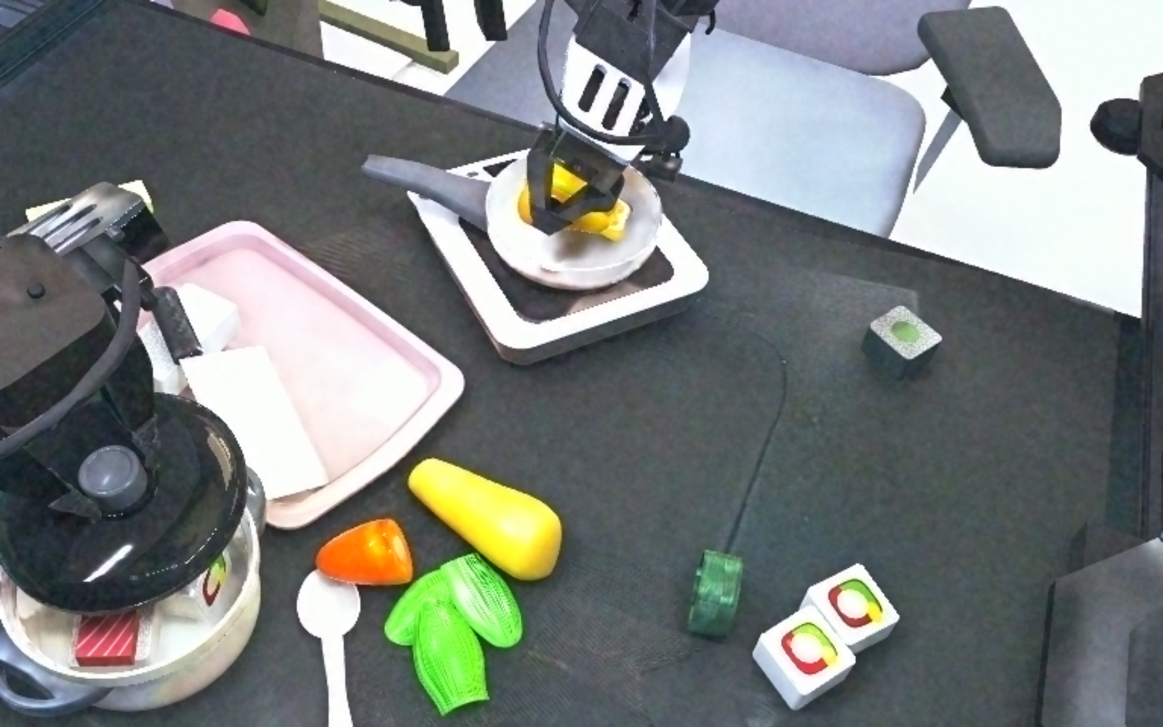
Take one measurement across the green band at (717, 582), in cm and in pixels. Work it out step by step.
True span: about 4.2 cm
Endpoints: (706, 634), (724, 554)
Span in the image = sqrt((724 - 706)^2 + (634 - 554)^2) = 82 px
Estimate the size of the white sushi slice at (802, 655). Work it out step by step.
True span: about 4.0 cm
Endpoints: (780, 624), (828, 690)
Span in the image = sqrt((828 - 780)^2 + (690 - 624)^2) = 82 px
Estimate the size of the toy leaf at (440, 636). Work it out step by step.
True span: about 5.8 cm
Endpoints: (427, 598), (464, 704)
Span in the image = sqrt((464 - 427)^2 + (704 - 598)^2) = 112 px
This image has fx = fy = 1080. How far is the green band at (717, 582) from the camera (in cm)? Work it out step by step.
Depth = focal length * true span / span in the image = 1080 * 4.2 / 82 = 55.3 cm
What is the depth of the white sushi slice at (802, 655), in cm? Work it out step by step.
Depth = focal length * true span / span in the image = 1080 * 4.0 / 82 = 52.7 cm
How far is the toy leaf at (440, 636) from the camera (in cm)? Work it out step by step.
Depth = focal length * true span / span in the image = 1080 * 5.8 / 112 = 55.9 cm
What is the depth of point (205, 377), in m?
0.619
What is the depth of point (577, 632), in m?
0.568
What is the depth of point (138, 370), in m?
0.453
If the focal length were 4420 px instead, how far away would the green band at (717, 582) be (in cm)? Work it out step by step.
Depth = focal length * true span / span in the image = 4420 * 4.2 / 82 = 226.4 cm
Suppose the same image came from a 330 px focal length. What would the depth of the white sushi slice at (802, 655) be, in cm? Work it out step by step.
Depth = focal length * true span / span in the image = 330 * 4.0 / 82 = 16.1 cm
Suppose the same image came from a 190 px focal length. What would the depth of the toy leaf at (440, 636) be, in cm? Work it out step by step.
Depth = focal length * true span / span in the image = 190 * 5.8 / 112 = 9.8 cm
